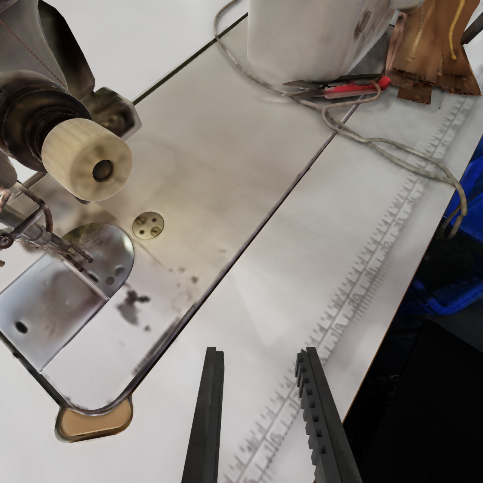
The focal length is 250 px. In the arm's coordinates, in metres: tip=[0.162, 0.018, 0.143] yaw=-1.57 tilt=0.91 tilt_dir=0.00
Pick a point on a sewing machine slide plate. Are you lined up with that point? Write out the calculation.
Sewing machine slide plate: at (68, 305)
Going straight down, the gripper lands at: (253, 357)
Gap right in the picture ≈ -0.127 m
Gap up in the picture ≈ 0.032 m
Picture right, in the arm's axes = (cos(yaw), sin(yaw)) = (cos(-1.57), sin(-1.57)) = (0.001, -1.000)
Picture up, in the arm's axes = (-sin(yaw), cos(yaw)) = (1.000, 0.001)
Move = gap right × picture right + gap up × picture up = -0.127 × (0.001, -1.000) + 0.032 × (1.000, 0.001) = (0.032, 0.127) m
Goal = tip + move = (0.162, 0.018) + (0.032, 0.127) = (0.194, 0.145) m
Length of the move = √(0.032² + 0.127²) = 0.131 m
Lined up (within 0.02 m)? 0.131 ≥ 0.02, so no
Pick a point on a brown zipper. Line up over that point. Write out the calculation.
Brown zipper: at (414, 51)
Going straight down, the gripper lands at: (253, 357)
Gap right in the picture ≈ 0.175 m
Gap up in the picture ≈ 0.292 m
Picture right, in the arm's axes = (cos(yaw), sin(yaw)) = (cos(-1.57), sin(-1.57)) = (0.001, -1.000)
Picture up, in the arm's axes = (-sin(yaw), cos(yaw)) = (1.000, 0.001)
Move = gap right × picture right + gap up × picture up = 0.175 × (0.001, -1.000) + 0.292 × (1.000, 0.001) = (0.292, -0.175) m
Goal = tip + move = (0.162, 0.018) + (0.292, -0.175) = (0.454, -0.157) m
Length of the move = √(0.292² + (-0.175)²) = 0.340 m
Already lined up (within 0.02 m)? 0.340 ≥ 0.02, so no
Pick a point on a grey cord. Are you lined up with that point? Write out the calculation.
Grey cord: at (463, 205)
Going straight down, the gripper lands at: (253, 357)
Gap right in the picture ≈ 0.167 m
Gap up in the picture ≈ 0.107 m
Picture right, in the arm's axes = (cos(yaw), sin(yaw)) = (cos(-1.57), sin(-1.57)) = (0.001, -1.000)
Picture up, in the arm's axes = (-sin(yaw), cos(yaw)) = (1.000, 0.001)
Move = gap right × picture right + gap up × picture up = 0.167 × (0.001, -1.000) + 0.107 × (1.000, 0.001) = (0.107, -0.167) m
Goal = tip + move = (0.162, 0.018) + (0.107, -0.167) = (0.269, -0.149) m
Length of the move = √(0.107² + (-0.167)²) = 0.198 m
Lined up (within 0.02 m)? 0.198 ≥ 0.02, so no
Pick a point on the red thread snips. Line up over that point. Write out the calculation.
Red thread snips: at (356, 85)
Going straight down, the gripper lands at: (253, 357)
Gap right in the picture ≈ 0.107 m
Gap up in the picture ≈ 0.243 m
Picture right, in the arm's axes = (cos(yaw), sin(yaw)) = (cos(-1.57), sin(-1.57)) = (0.001, -1.000)
Picture up, in the arm's axes = (-sin(yaw), cos(yaw)) = (1.000, 0.001)
Move = gap right × picture right + gap up × picture up = 0.107 × (0.001, -1.000) + 0.243 × (1.000, 0.001) = (0.243, -0.107) m
Goal = tip + move = (0.162, 0.018) + (0.243, -0.107) = (0.405, -0.089) m
Length of the move = √(0.243² + (-0.107)²) = 0.266 m
Already lined up (within 0.02 m)? 0.266 ≥ 0.02, so no
